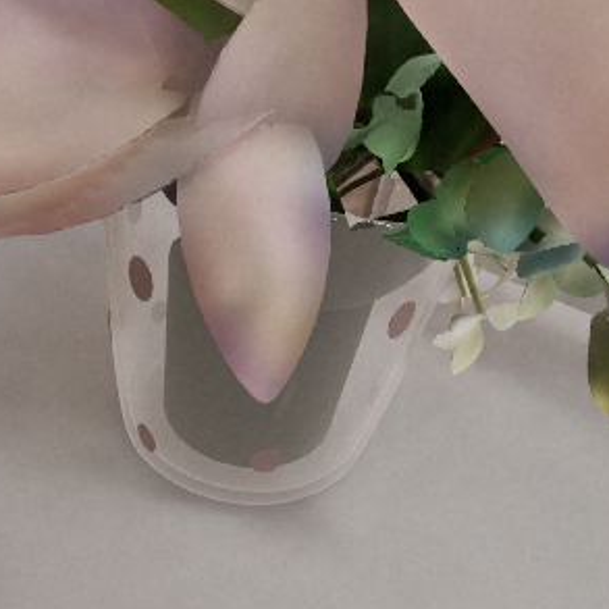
Operator: I'm wondering how far point (100, 472) is from point (67, 576). [millimeters]
Robot: 30 mm
Operator: I need to know which of point (522, 248) and point (547, 420) is farther from the camera.
Robot: point (547, 420)
Operator: Could you estimate how far point (55, 333) is from the camera (millimeters)?
Robot: 162 mm
Operator: If I'm looking through this camera, how far away is point (377, 138) (millimeters)?
Robot: 70 mm
Operator: Looking at this photo, is point (65, 422) or point (67, 576) farther from where the picture was taken?
Robot: point (65, 422)
Operator: If I drew a straight line from point (547, 420) to point (65, 422), how long would it be (millimeters)?
Robot: 203 mm
